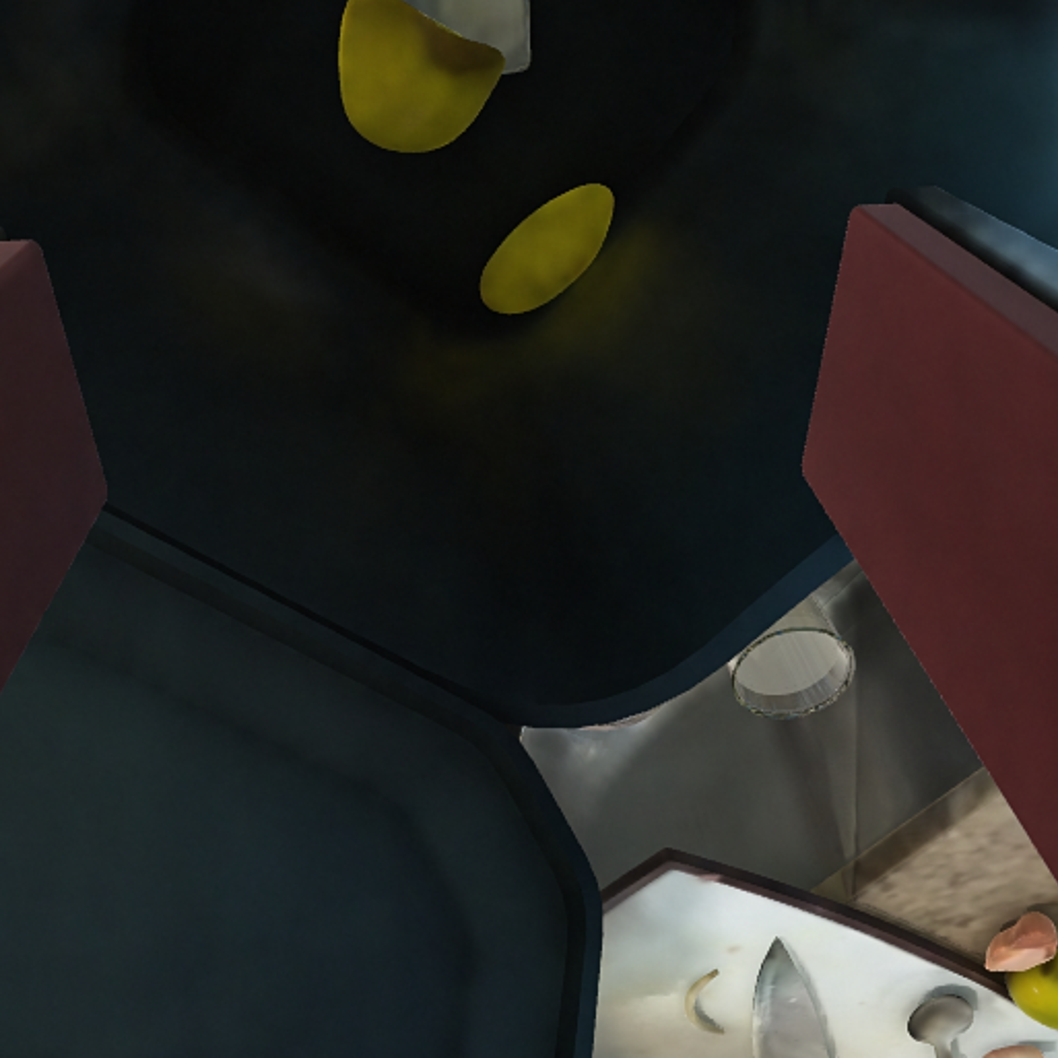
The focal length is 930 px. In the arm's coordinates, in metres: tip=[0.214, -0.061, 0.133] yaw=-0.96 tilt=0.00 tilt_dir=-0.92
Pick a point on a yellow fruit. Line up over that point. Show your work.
Yellow fruit: pixel (438, 89)
Spot straight below the gripper: (440, 38)
Gap right in the image ≈ -0.001 m
Gap up in the image ≈ -0.012 m
Image right, in the arm's axes = (cos(yaw), sin(yaw)) = (cos(-0.96), sin(-0.96)) = (0.574, -0.819)
Image up, in the arm's axes = (-sin(yaw), cos(yaw)) = (0.819, 0.574)
Move = gap right × image right + gap up × image up = -0.001 × (0.574, -0.819) + (-0.012) × (0.819, 0.574) = (-0.010, -0.006) m
Goal = tip + move = (0.214, -0.061) + (-0.010, -0.006) = (0.204, -0.067) m
Distance to move = √((-0.010)² + (-0.006)²) = 0.012 m
Lined up to begin with (within 0.02 m)? 0.012 < 0.02, so yes
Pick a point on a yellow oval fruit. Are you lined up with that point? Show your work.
Yellow oval fruit: pixel (539, 244)
Spot straight below the gripper: (440, 38)
Gap right in the image ≈ 0.029 m
Gap up in the image ≈ -0.064 m
Image right, in the arm's axes = (cos(yaw), sin(yaw)) = (cos(-0.96), sin(-0.96)) = (0.574, -0.819)
Image up, in the arm's axes = (-sin(yaw), cos(yaw)) = (0.819, 0.574)
Move = gap right × image right + gap up × image up = 0.029 × (0.574, -0.819) + (-0.064) × (0.819, 0.574) = (-0.036, -0.060) m
Goal = tip + move = (0.214, -0.061) + (-0.036, -0.060) = (0.178, -0.121) m
Distance to move = √((-0.036)² + (-0.060)²) = 0.070 m
Lined up (within 0.02 m)? 0.070 ≥ 0.02, so no
